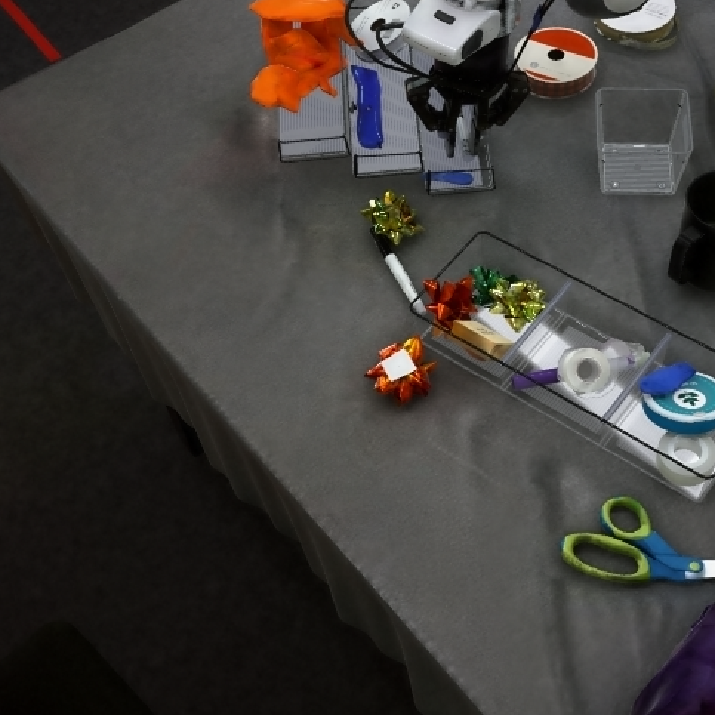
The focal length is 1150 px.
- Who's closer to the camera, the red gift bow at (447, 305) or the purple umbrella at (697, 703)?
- the purple umbrella
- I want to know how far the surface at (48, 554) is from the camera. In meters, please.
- 1.88 meters
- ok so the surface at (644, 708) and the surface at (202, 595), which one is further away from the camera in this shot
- the surface at (202, 595)
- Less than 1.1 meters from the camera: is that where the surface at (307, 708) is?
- no
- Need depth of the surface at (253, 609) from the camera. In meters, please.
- 1.79 meters
